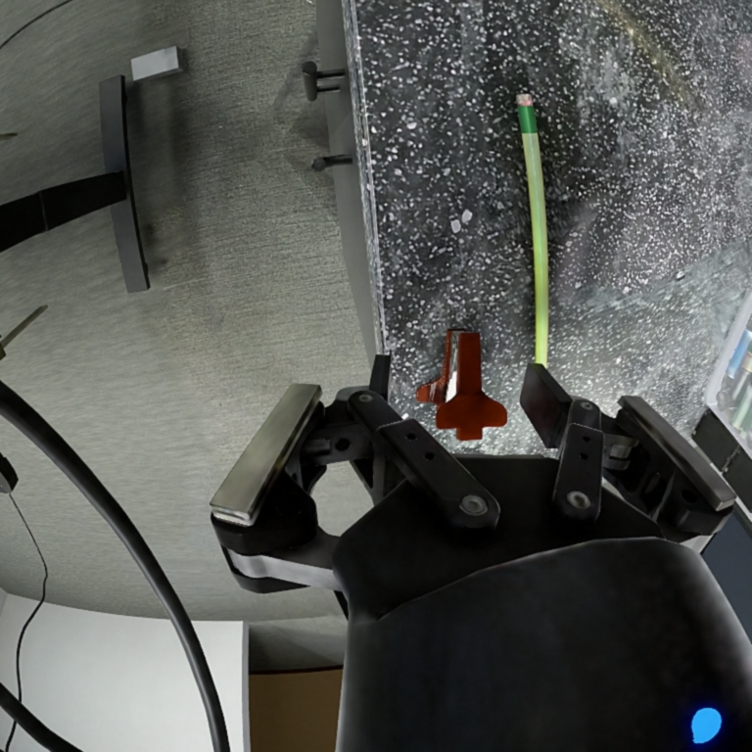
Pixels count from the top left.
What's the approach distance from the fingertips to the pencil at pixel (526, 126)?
1.5cm.

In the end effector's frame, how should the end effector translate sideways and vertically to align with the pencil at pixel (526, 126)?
Right by 2.9cm, then up by 11.6cm.

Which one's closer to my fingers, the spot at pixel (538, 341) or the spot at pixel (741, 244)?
The spot at pixel (538, 341).

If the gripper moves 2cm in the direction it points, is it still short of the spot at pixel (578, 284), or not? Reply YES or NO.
YES.

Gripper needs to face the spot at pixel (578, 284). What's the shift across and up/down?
Right by 7.7cm, then up by 3.8cm.

